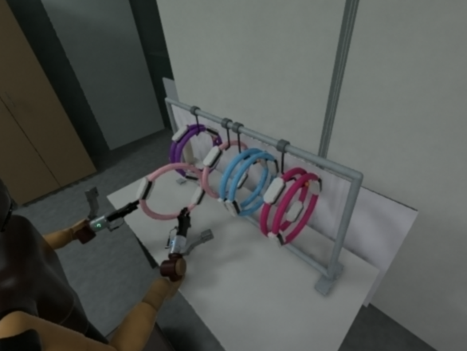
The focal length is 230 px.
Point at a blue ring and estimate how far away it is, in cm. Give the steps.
Pixel: (275, 166)
Opposite edges: (235, 216), (267, 153)
Size in pixels = √((267 − 235)² + (216 − 153)²) = 71 px
Physical size ≈ 27.4 cm
Distance from the camera = focal length × physical size / size in pixels = 230 × 27.4 / 71 = 88.8 cm
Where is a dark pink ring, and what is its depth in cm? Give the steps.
Pixel: (276, 231)
Opposite edges: (276, 247), (313, 173)
Size in pixels = √((313 − 276)² + (247 − 173)²) = 83 px
Physical size ≈ 27.5 cm
Distance from the camera = focal length × physical size / size in pixels = 230 × 27.5 / 83 = 76.2 cm
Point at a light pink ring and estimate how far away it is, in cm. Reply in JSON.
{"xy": [144, 191], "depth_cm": 87.9}
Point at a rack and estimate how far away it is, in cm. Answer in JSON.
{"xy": [280, 145], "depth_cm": 71.3}
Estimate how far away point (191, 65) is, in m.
1.655
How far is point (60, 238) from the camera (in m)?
0.897
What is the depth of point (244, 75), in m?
1.334
